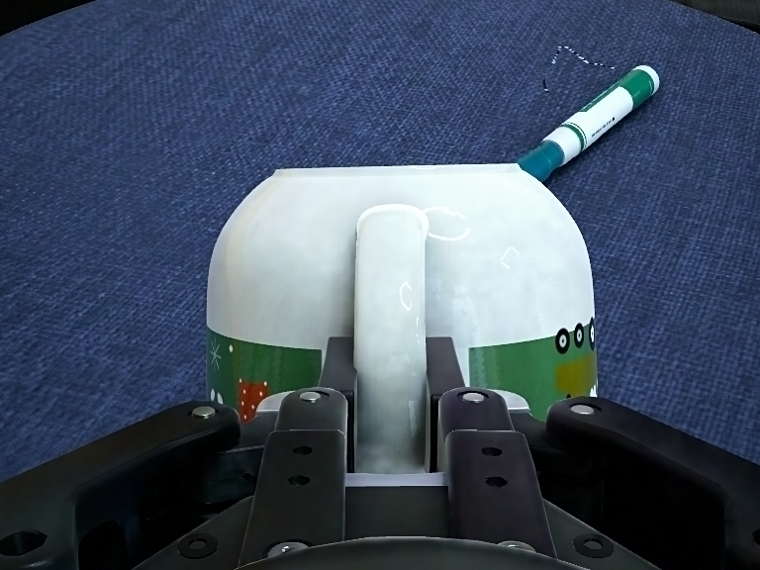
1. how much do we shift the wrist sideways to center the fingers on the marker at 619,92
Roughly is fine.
12 cm right
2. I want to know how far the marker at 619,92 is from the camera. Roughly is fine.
Approximately 46 cm
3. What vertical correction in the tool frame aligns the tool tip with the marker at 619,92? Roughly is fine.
5 cm up
